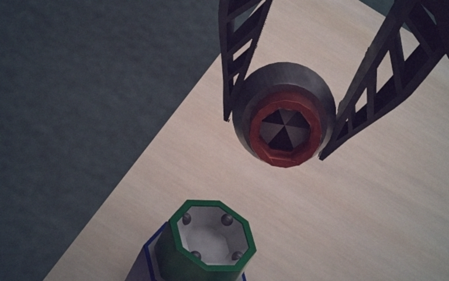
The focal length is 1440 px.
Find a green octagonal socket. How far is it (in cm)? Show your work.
Location: (217, 256)
Opposite edges: (157, 240), (253, 240)
Size in the image = 253 - 157 = 96 px
Physical size ≈ 3.3 cm
Depth = focal length * physical size / size in the image = 1440 * 3.3 / 96 = 49.5 cm
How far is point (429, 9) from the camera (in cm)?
43.5
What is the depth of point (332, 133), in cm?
46.6
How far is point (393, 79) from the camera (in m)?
0.466
